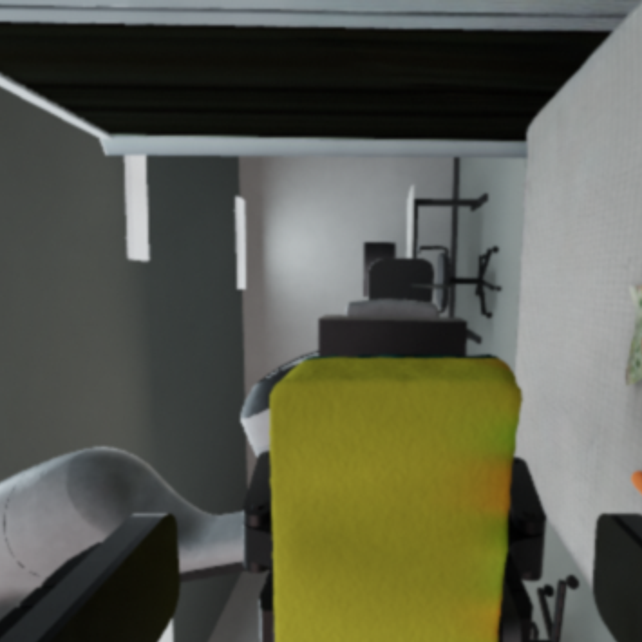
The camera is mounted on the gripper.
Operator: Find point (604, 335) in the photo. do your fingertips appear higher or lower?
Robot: lower
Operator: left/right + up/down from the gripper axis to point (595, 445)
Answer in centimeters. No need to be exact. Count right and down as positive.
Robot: 24, 12
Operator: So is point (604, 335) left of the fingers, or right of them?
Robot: right
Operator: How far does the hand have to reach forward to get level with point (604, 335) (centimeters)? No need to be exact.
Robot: 35
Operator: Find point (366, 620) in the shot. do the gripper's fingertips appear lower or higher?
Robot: higher
